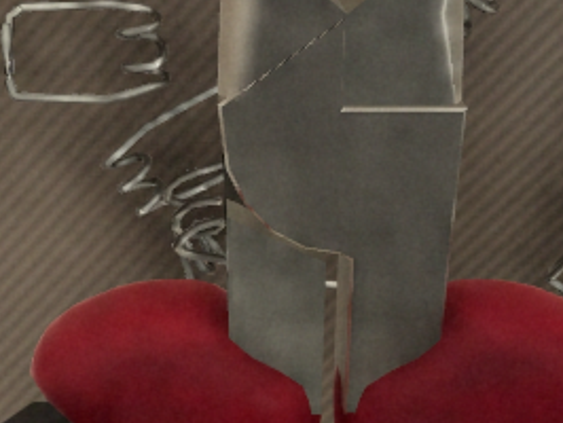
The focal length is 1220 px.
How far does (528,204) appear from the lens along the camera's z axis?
16.1cm

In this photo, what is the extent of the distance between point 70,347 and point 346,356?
2.1 centimetres

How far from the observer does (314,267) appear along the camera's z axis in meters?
0.091

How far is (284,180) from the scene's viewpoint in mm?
89

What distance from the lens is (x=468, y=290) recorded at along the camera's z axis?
0.098 meters

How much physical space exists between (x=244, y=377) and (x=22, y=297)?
0.254 ft

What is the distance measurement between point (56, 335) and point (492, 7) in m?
0.075

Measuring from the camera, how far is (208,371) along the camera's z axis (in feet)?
0.300

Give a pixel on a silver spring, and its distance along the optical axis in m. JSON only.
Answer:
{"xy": [197, 201], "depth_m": 0.148}

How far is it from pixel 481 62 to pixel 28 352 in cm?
7.2

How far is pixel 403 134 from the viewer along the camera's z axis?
0.288 feet

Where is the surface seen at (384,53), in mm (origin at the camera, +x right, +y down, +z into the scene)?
(7, -11, 86)

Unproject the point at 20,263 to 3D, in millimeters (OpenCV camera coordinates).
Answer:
(-35, 7, 161)

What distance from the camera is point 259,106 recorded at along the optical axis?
0.284 ft

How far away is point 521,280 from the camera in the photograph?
0.541 ft
